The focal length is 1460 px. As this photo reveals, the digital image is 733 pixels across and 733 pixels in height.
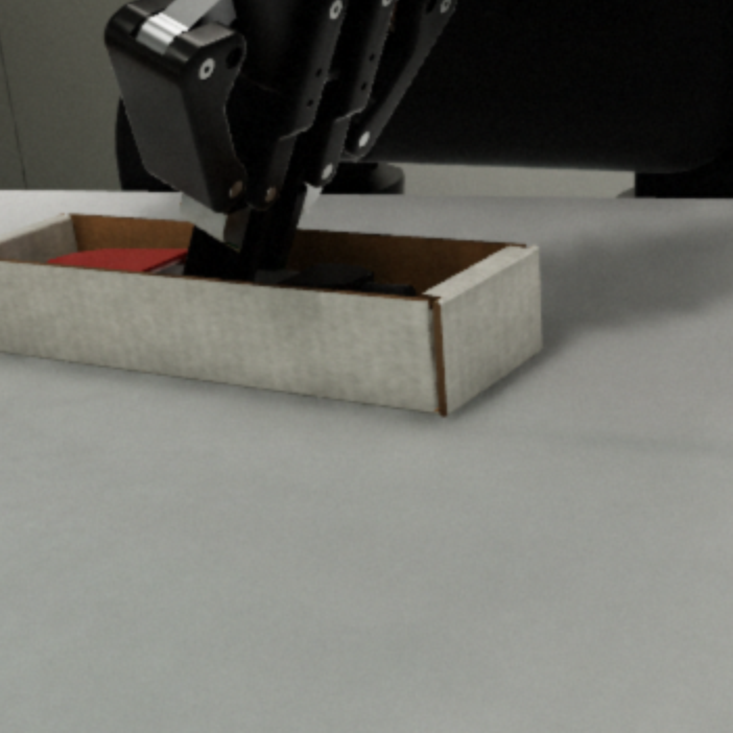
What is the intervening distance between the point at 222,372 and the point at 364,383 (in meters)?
0.051

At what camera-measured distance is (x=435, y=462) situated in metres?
0.361

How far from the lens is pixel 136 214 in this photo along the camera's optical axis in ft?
2.180

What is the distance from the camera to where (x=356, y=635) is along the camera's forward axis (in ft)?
0.933

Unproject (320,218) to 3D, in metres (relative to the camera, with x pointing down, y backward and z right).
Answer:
(-0.063, -0.622, -0.019)

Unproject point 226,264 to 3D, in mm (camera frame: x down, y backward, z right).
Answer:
(-30, -432, -41)

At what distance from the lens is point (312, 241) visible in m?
0.462

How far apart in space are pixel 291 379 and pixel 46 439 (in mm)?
70

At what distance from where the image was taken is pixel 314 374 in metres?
0.408

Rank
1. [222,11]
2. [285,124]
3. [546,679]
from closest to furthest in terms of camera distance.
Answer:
[546,679], [222,11], [285,124]

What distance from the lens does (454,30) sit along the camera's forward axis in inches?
23.39

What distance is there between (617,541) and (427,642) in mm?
55

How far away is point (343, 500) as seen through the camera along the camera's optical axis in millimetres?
346

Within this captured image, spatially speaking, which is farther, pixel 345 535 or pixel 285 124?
pixel 285 124

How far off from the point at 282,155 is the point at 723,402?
138mm

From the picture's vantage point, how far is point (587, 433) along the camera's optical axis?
36.9 centimetres

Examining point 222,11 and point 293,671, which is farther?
point 222,11

